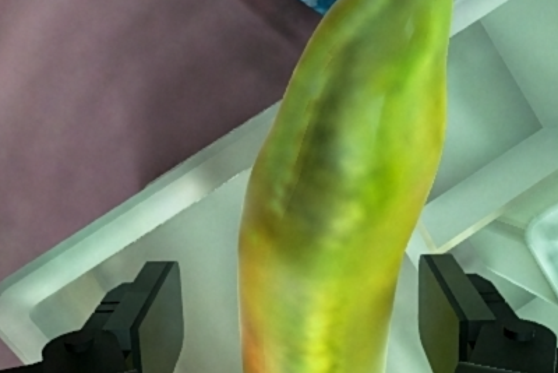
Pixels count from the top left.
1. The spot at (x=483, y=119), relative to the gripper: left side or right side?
right
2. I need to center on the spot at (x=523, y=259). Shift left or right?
right
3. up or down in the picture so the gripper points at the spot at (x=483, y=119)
up
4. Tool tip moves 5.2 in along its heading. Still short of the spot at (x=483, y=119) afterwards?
no
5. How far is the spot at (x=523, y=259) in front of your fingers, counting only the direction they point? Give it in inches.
~0.4 in
